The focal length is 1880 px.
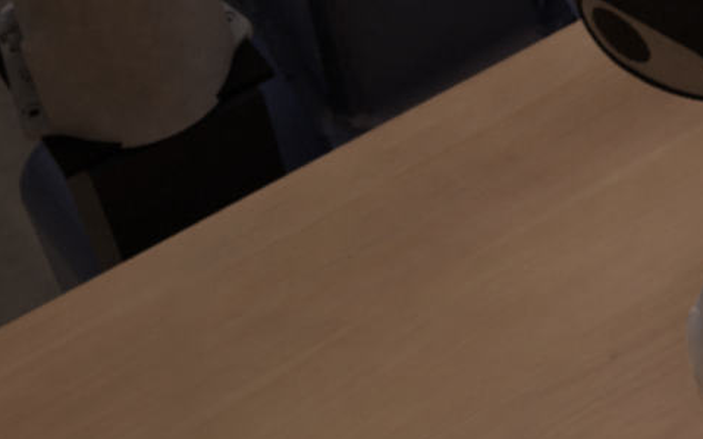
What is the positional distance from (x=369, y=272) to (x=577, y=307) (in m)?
0.142

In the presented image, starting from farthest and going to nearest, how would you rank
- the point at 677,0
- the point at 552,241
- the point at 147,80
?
1. the point at 147,80
2. the point at 552,241
3. the point at 677,0

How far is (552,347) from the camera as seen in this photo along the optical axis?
1.164 m

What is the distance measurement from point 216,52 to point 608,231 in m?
0.331

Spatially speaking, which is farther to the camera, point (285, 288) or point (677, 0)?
point (285, 288)

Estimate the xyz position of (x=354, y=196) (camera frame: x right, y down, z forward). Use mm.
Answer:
(2, -16, 1284)

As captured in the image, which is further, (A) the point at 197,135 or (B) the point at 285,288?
(A) the point at 197,135

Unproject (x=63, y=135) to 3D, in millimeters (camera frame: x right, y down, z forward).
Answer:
(-209, -61, 1369)

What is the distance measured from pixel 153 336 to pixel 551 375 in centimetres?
26.4

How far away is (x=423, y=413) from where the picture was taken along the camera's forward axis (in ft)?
3.763

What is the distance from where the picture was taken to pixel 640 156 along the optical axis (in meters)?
1.262

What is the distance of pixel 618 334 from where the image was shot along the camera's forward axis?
116.2 centimetres

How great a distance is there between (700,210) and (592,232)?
7.2cm

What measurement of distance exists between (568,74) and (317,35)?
23.7cm

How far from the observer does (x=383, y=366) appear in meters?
1.178

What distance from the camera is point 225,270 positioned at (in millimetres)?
1257

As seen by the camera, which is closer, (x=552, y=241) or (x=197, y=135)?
(x=552, y=241)

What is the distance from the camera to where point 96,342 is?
1234mm

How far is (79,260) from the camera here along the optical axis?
181.3 centimetres

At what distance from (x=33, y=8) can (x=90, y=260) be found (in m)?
0.519

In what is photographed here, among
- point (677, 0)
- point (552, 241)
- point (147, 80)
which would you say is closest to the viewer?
point (677, 0)

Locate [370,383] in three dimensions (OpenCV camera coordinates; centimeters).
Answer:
(1.2, 10.2, 117.0)

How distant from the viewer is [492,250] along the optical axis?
1228mm
